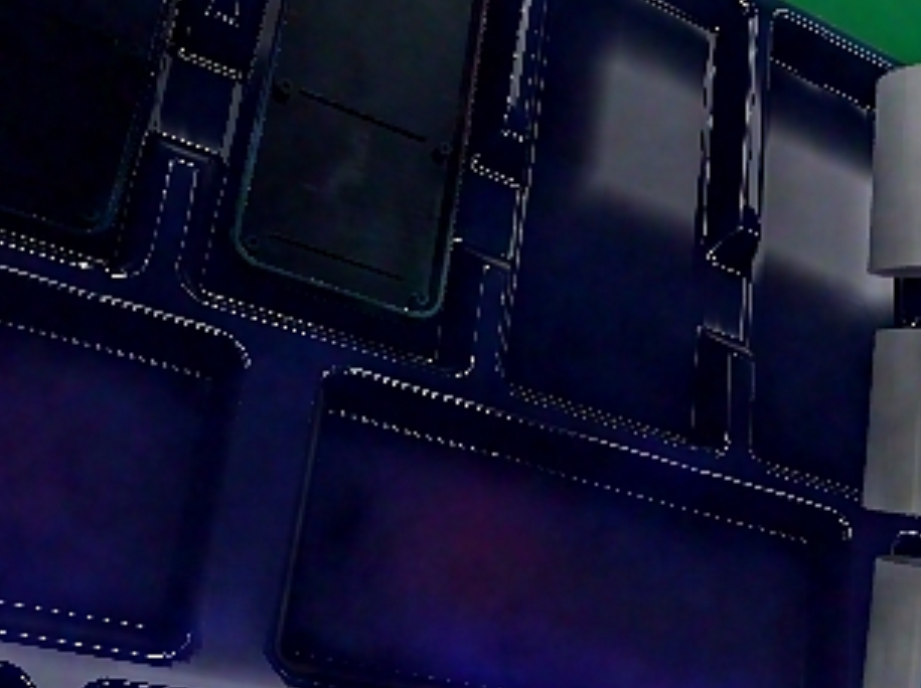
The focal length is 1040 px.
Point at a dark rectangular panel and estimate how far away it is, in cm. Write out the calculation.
Position in the image: (342, 134)
Edge pixels: (259, 102), (467, 133)
Span in the image = √((467 - 259)² + (133 - 102)²) = 210 px
True span ≈ 5.4 cm
Distance from the camera = focal length · true span / span in the image = 1040 · 5.4 / 210 = 26.7 cm
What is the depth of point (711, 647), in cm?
27.8
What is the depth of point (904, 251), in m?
0.13
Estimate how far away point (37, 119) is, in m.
0.23
